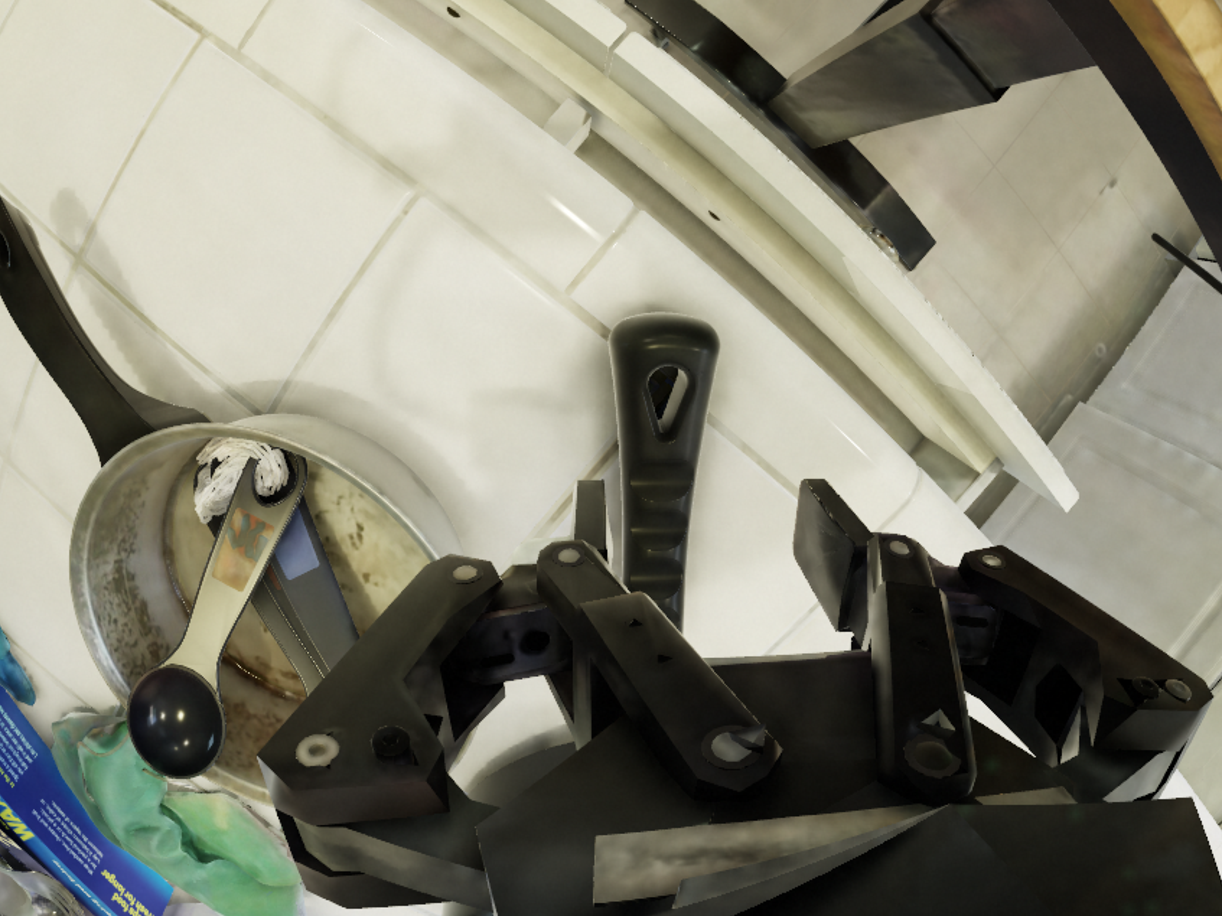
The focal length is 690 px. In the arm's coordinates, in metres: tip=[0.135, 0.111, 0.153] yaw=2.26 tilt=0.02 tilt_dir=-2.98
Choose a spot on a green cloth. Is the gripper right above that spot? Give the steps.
Green cloth: at (185, 828)
Going straight down, the gripper lands at: (669, 436)
Gap right in the picture ≈ -0.265 m
Gap up in the picture ≈ -0.242 m
Picture right, in the arm's axes = (cos(yaw), sin(yaw)) = (cos(2.26), sin(2.26)) = (-0.636, 0.772)
Picture up, in the arm's axes = (-sin(yaw), cos(yaw)) = (-0.772, -0.636)
Move = gap right * picture right + gap up * picture up = -0.265 * (-0.636, 0.772) + (-0.242) * (-0.772, -0.636) = (0.355, -0.051) m
Goal = tip + move = (0.135, 0.111) + (0.355, -0.051) = (0.490, 0.060) m
Length of the move = sqrt(0.355^2 + (-0.051)^2) = 0.359 m
Lined up (within 0.02 m)? 0.359 >= 0.02, so no
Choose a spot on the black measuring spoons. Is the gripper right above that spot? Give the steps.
Black measuring spoons: at (256, 560)
Going straight down, the gripper lands at: (669, 436)
Gap right in the picture ≈ -0.147 m
Gap up in the picture ≈ -0.041 m
Picture right, in the arm's axes = (cos(yaw), sin(yaw)) = (cos(2.26), sin(2.26)) = (-0.636, 0.772)
Picture up, in the arm's axes = (-sin(yaw), cos(yaw)) = (-0.772, -0.636)
Move = gap right * picture right + gap up * picture up = -0.147 * (-0.636, 0.772) + (-0.041) * (-0.772, -0.636) = (0.125, -0.087) m
Goal = tip + move = (0.135, 0.111) + (0.125, -0.087) = (0.260, 0.024) m
Length of the move = sqrt(0.125^2 + (-0.087)^2) = 0.152 m
Lined up (within 0.02 m)? 0.152 >= 0.02, so no
